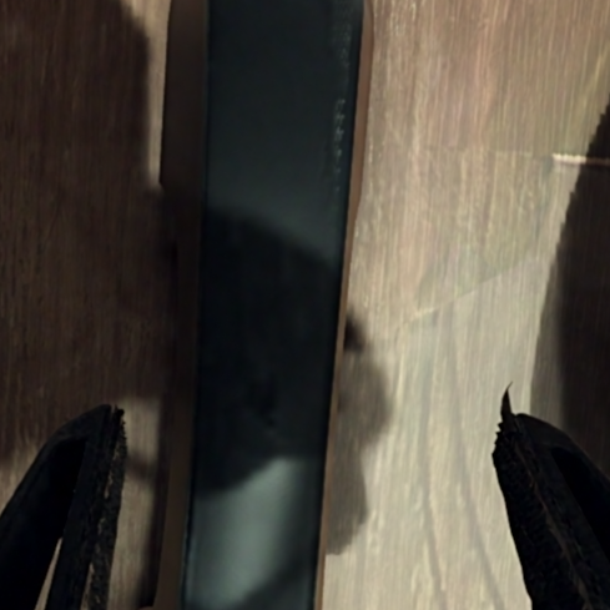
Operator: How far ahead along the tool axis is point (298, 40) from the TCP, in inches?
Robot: 3 inches
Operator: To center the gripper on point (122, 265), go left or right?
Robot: left
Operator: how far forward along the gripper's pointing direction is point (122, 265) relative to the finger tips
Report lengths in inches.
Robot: 3 inches
